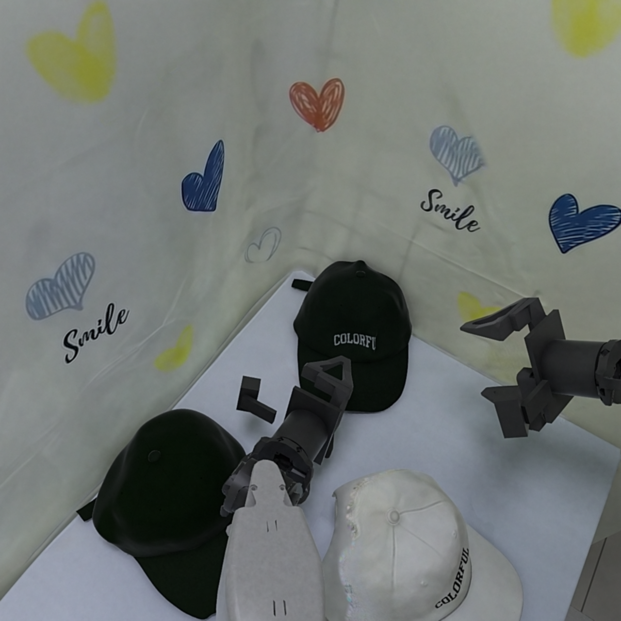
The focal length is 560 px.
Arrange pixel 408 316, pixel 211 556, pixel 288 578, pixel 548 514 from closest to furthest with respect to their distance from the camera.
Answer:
pixel 288 578, pixel 211 556, pixel 548 514, pixel 408 316

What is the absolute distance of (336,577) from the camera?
615 millimetres

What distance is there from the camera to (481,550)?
707mm

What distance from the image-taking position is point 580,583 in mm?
1409

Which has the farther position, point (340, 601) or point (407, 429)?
point (407, 429)

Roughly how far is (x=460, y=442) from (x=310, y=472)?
298 millimetres

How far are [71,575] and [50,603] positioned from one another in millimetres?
37

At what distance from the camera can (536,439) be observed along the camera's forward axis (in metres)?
0.84

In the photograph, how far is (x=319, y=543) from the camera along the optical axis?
2.439 ft

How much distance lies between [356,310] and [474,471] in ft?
0.95

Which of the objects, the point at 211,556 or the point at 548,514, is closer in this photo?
the point at 211,556

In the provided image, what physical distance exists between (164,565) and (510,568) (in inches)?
17.19

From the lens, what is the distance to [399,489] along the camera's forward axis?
2.078 ft

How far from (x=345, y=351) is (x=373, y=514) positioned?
1.020 ft

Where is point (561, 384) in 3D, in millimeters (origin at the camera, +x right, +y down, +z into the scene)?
(252, 74, 559)

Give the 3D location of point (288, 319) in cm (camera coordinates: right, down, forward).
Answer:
(-3.8, 1.6, 94.7)

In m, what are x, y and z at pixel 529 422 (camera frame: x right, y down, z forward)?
(0.209, 0.106, 0.529)

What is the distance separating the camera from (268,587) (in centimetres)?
48.9

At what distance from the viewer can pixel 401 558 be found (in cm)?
59.3

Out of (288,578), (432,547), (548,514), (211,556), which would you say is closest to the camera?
(288,578)

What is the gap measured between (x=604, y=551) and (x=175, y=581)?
4.080 ft

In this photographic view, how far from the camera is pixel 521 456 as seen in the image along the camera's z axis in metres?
0.82

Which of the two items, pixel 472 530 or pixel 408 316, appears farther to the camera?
pixel 408 316
